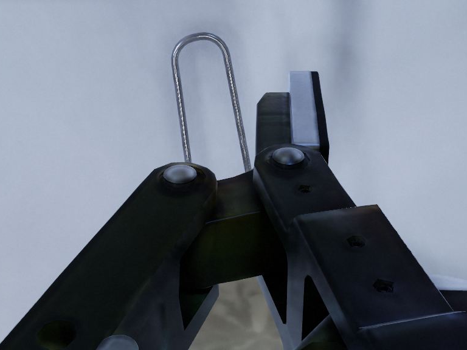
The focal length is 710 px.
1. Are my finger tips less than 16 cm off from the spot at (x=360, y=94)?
Yes.
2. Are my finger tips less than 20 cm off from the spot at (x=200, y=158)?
Yes.
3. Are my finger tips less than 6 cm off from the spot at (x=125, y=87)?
No.
